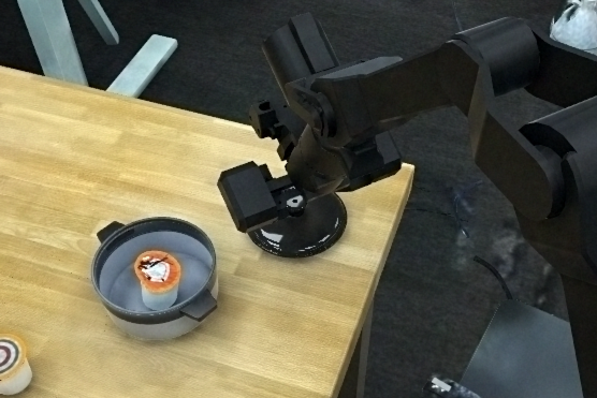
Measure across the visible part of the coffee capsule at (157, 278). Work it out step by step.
Real size: about 4.1 cm
Edges: (140, 283), (181, 273)
Size in pixels = sqrt((181 - 140)^2 + (283 - 273)^2) = 42 px
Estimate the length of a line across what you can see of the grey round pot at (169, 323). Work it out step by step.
Real size: about 12.4 cm
Edges: (91, 278), (217, 278)
Size in pixels = 217 - 91 = 126 px
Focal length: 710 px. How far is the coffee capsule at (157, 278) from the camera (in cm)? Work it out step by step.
Distance from the camera = focal length * real size / size in pixels = 710 * 4.1 / 42 = 69.3 cm
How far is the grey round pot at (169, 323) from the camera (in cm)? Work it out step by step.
Distance from the camera = focal length * real size / size in pixels = 710 * 12.4 / 126 = 69.9 cm
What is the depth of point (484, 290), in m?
1.655
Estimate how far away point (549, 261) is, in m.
0.375
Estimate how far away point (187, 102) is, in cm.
203.0
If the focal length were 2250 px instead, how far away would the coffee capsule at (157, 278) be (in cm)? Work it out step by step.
Distance from the camera = focal length * real size / size in pixels = 2250 * 4.1 / 42 = 219.6 cm
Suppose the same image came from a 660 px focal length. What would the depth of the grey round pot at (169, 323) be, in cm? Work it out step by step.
Distance from the camera = focal length * real size / size in pixels = 660 * 12.4 / 126 = 65.0 cm
